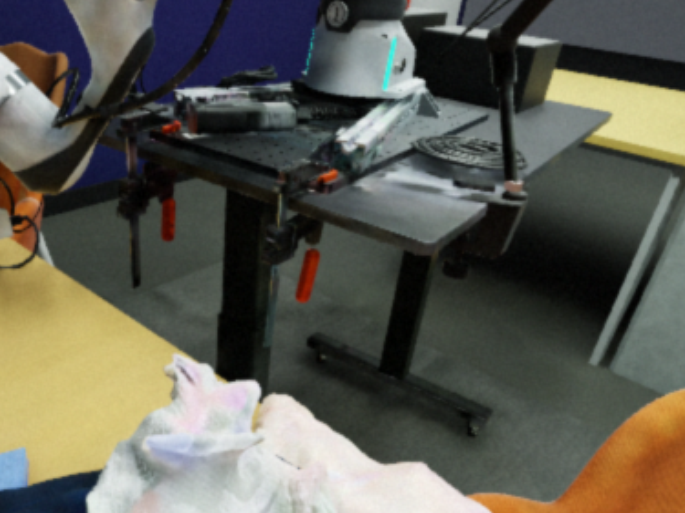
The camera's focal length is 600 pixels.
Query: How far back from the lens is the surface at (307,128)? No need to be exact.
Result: 3 ft
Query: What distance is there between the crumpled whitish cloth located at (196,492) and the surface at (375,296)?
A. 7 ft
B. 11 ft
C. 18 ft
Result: A. 7 ft
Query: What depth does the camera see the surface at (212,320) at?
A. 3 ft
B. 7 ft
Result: B. 7 ft
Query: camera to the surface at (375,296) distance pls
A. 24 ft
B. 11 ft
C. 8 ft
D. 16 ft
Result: C. 8 ft
